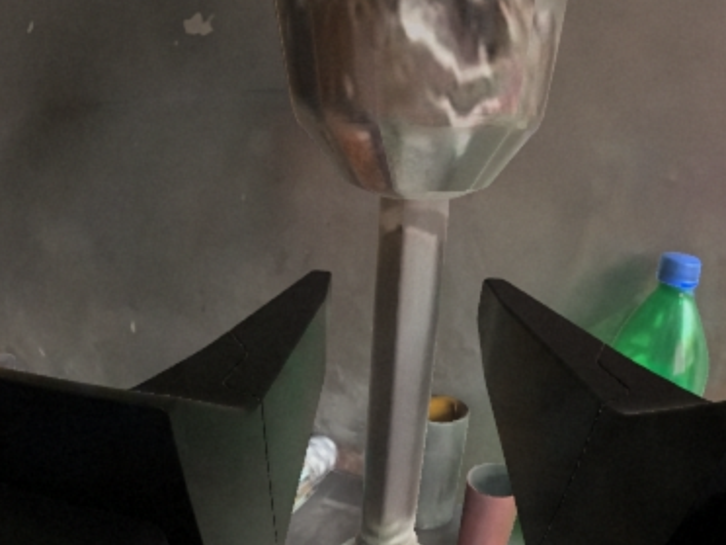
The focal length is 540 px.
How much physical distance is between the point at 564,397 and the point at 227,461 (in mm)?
46

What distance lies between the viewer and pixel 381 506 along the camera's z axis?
12.0cm

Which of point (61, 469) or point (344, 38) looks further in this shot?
point (344, 38)

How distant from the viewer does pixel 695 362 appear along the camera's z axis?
1.043 ft

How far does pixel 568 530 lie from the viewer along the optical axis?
0.07 meters

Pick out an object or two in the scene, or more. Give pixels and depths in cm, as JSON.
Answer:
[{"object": "hanging drill", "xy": [426, 36], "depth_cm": 7.1}, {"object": "dusty red tube", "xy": [492, 481], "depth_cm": 39.8}]

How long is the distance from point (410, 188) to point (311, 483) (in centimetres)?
43.7

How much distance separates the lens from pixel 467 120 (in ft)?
0.26

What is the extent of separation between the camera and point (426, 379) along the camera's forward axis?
111 mm

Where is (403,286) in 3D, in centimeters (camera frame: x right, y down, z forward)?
(0.8, 0.3, 10.3)

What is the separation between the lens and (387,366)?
0.357ft

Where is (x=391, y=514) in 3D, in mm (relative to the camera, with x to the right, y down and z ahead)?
(7, 59, 120)

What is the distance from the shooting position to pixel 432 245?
10.1 cm

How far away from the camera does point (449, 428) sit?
41.9 centimetres

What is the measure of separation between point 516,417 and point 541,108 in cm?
5.3

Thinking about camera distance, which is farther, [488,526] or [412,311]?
[488,526]

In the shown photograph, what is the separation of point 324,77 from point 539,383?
0.190ft

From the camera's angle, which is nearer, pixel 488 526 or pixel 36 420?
pixel 36 420
